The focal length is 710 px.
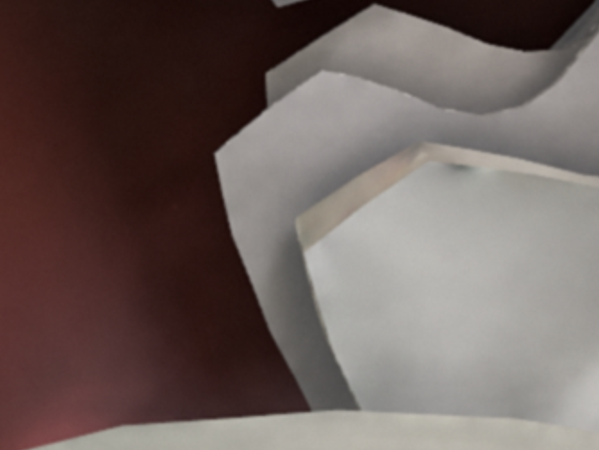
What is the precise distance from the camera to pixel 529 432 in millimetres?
97

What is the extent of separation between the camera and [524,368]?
0.410 ft

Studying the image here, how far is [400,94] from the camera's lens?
0.123m

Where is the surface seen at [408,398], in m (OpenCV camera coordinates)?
(0.019, 0.032, 0.126)

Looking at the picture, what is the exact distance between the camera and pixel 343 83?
0.122 meters

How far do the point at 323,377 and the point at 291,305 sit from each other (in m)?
0.018

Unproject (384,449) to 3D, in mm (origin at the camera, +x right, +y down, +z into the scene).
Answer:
(11, 30, 92)

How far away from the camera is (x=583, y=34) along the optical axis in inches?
6.27

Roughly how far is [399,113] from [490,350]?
0.044 meters

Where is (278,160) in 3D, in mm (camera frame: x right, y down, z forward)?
(-4, -11, 126)

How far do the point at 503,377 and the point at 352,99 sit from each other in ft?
0.182

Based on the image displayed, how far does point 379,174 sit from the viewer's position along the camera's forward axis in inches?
4.63

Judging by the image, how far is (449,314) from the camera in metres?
0.121

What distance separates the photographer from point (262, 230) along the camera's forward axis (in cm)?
13.0

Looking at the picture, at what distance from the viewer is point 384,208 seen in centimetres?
11.3
